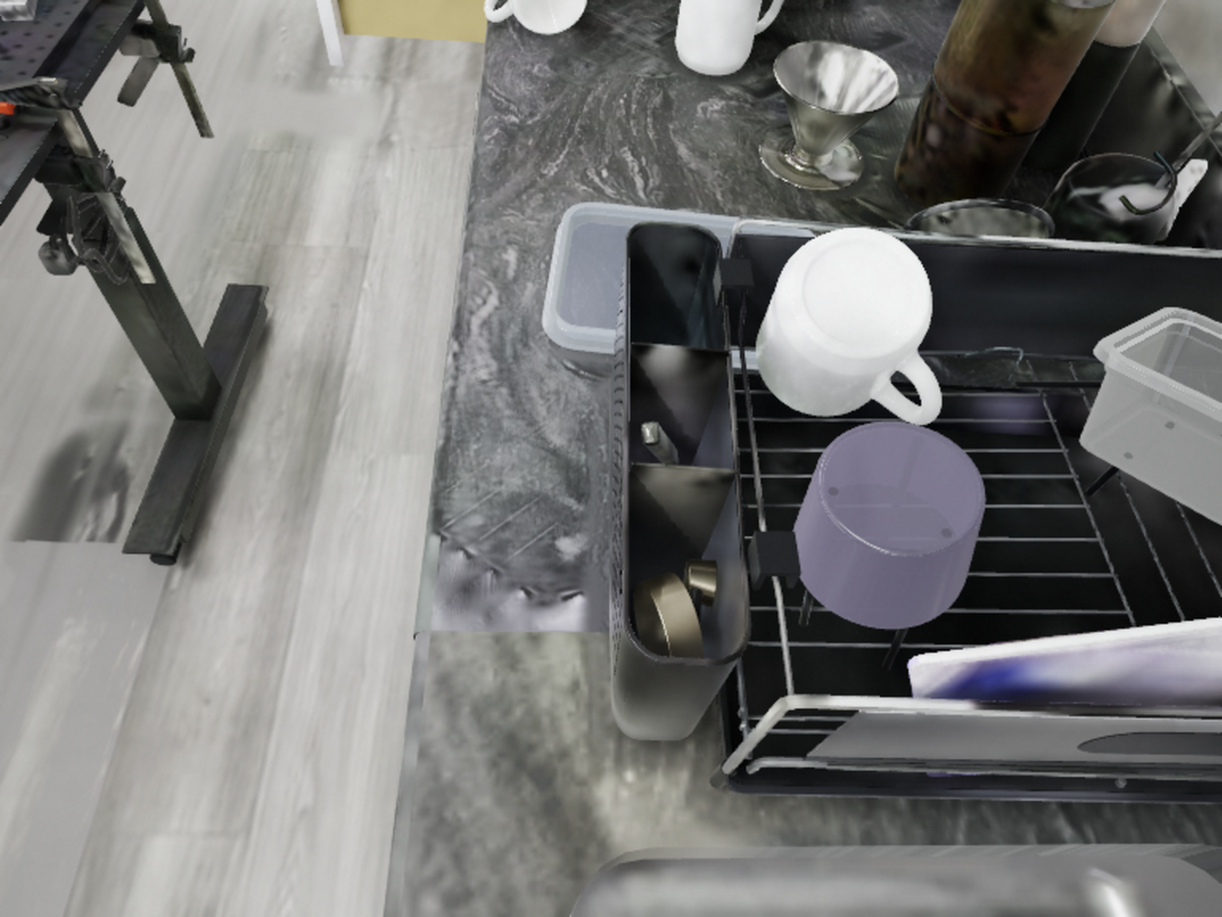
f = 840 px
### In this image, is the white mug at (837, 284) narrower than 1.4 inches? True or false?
False

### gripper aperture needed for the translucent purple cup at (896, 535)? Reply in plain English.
In reality, the translucent purple cup at (896, 535) is 2.8 inches wide.

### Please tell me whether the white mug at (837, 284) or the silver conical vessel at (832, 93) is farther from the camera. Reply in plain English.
Between the white mug at (837, 284) and the silver conical vessel at (832, 93), the greater distance from the camera belongs to the silver conical vessel.

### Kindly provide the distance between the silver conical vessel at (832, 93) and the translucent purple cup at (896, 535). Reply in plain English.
The segment joining the silver conical vessel at (832, 93) and the translucent purple cup at (896, 535) has a length of 22.4 inches.

